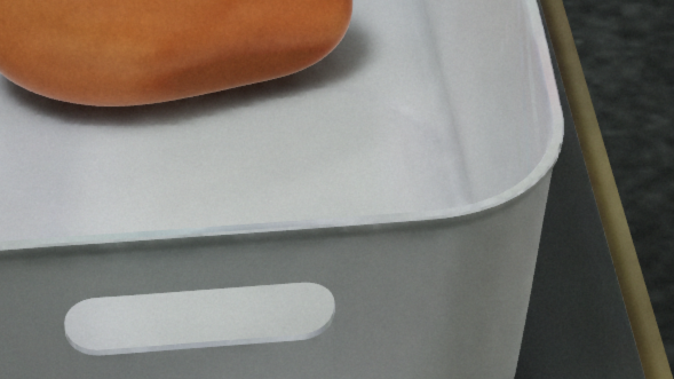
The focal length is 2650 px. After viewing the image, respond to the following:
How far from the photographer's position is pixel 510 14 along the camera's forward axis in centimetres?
76.7

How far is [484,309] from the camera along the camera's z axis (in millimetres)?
702

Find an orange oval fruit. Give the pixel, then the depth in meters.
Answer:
[219,14], 0.836 meters

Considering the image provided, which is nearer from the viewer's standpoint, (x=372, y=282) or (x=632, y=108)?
(x=372, y=282)

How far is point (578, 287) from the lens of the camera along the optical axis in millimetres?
793

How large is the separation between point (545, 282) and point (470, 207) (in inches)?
5.03

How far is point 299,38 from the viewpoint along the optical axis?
0.850 metres

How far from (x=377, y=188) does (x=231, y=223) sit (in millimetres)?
48

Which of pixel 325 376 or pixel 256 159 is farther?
pixel 256 159

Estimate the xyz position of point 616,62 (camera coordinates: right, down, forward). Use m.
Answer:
(0.237, -0.108, 2.250)

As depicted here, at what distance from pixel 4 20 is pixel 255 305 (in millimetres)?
130

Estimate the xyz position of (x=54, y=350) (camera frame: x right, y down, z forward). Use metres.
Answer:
(-0.073, 0.042, 0.687)

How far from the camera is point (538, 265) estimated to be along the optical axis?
802 mm

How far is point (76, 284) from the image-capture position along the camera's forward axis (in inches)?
26.48

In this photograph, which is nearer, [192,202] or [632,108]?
[192,202]

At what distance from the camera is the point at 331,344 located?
0.697 m

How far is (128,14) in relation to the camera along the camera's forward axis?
82.7cm

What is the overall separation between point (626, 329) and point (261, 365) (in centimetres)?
13.2
